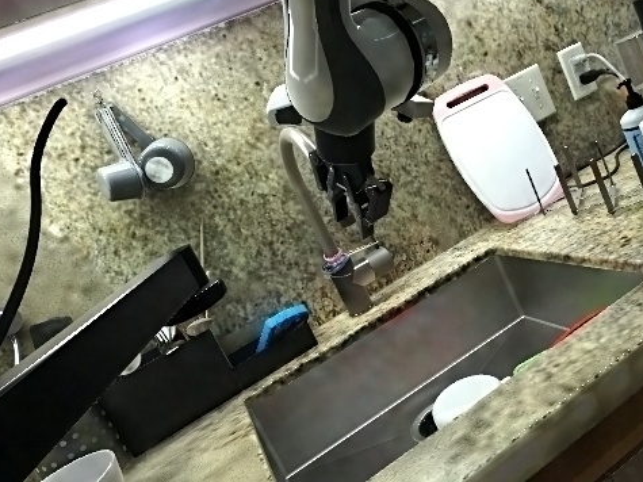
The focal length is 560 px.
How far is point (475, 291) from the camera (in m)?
1.024
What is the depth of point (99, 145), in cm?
91.8
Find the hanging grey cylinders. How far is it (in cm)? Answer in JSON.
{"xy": [165, 160], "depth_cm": 88.7}
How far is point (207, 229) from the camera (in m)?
0.979
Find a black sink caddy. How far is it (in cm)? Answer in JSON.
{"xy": [196, 382], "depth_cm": 88.5}
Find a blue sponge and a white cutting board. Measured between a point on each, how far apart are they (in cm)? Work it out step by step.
Blue sponge: at (275, 325), depth ≈ 91.1 cm
White cutting board: at (490, 142), depth ≈ 112.5 cm
Difference across the image ≈ 51.1 cm
Depth difference = 112.5 - 91.1 = 21.4 cm
Straight-line distance = √(difference across the image² + depth difference²) = √(51.1² + 21.4²) = 55.4 cm
